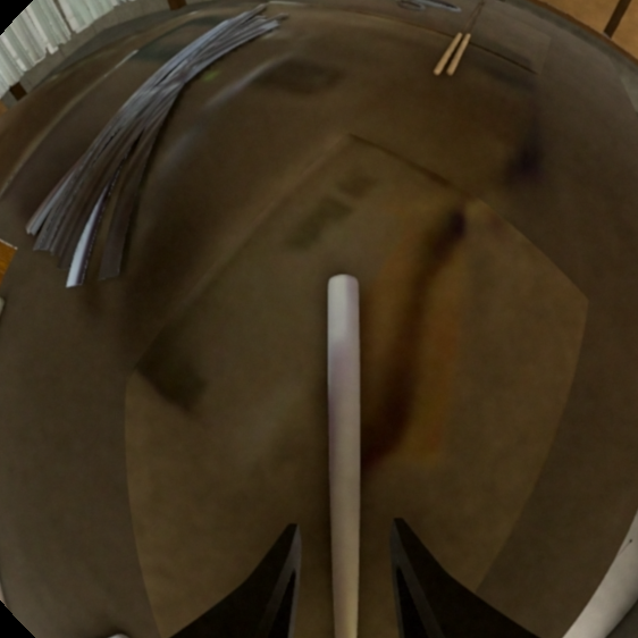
* **left-right and up-down from the gripper's centerline to the thin white stick at (343, 476):** Left 0.1 cm and up 1.4 cm.
* **claw alignment to the thin flat strip at (110, 268):** Left 12.1 cm and up 8.6 cm.
* **the thin flat strip at (110, 268) offset from the jaw tips along pointing direction:** 6.2 cm.
* **depth at the thin white stick at (343, 476):** 9.7 cm.
* **shift to point the jaws at the spot at (344, 487):** Left 0.0 cm and up 1.0 cm.
* **lateral correction for the spot at (91, 215):** Left 15.9 cm.
